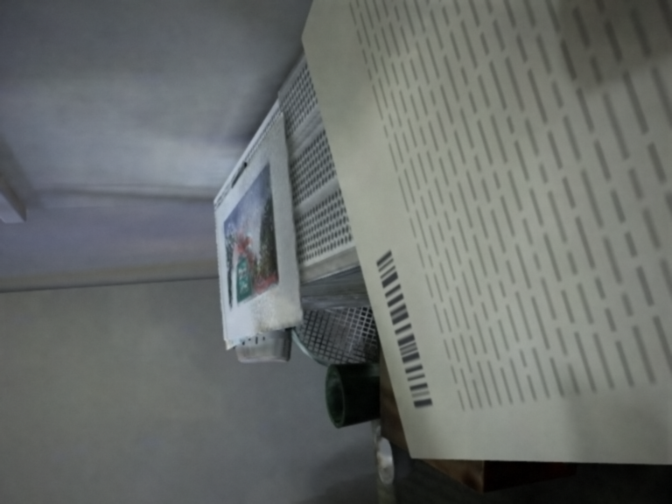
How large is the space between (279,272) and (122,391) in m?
1.412

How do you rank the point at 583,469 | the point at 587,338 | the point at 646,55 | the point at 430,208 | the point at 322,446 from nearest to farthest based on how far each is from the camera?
1. the point at 646,55
2. the point at 587,338
3. the point at 430,208
4. the point at 583,469
5. the point at 322,446

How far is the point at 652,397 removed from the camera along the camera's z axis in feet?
0.318

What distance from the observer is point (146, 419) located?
5.559 feet

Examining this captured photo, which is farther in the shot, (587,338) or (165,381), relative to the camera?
(165,381)

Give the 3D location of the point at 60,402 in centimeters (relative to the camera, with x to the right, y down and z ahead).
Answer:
(-66.5, 36.5, 164.1)

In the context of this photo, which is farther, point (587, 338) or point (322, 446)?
point (322, 446)

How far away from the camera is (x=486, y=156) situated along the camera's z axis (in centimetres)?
12.8

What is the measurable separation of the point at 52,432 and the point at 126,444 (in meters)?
0.174

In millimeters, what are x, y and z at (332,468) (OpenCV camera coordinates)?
(-11, 579, 1817)

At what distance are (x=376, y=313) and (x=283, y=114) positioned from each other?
0.205 m

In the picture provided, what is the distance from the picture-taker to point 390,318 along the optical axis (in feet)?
0.638

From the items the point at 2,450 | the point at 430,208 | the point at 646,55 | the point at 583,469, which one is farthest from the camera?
the point at 2,450

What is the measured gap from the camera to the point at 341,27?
0.622 feet

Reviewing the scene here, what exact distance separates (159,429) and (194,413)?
0.304 ft

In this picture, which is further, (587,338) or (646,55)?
(587,338)

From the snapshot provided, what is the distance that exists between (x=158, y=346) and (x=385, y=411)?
0.685 meters

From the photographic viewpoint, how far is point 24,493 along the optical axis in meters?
1.593

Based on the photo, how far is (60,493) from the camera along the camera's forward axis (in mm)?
1615

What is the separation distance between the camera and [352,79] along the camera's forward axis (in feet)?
0.620

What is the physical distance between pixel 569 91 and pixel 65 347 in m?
1.727

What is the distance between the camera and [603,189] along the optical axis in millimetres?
99

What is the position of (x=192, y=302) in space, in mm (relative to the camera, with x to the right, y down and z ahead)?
(-372, 131, 1766)
